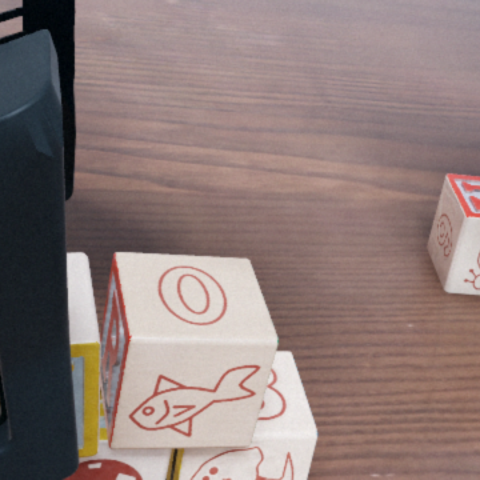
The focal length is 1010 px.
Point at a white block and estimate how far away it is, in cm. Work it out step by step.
Pixel: (166, 354)
Edge pixels: (189, 256), (189, 447)
Size in pixels = 447 - 256 = 191 px
Real size ≈ 4.0 cm
Depth = focal length × real size / size in pixels = 1010 × 4.0 / 191 = 21.2 cm
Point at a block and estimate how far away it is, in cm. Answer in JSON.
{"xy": [468, 234], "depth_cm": 32.4}
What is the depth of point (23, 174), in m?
0.113
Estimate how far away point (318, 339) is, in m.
0.301
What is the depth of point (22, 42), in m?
0.123
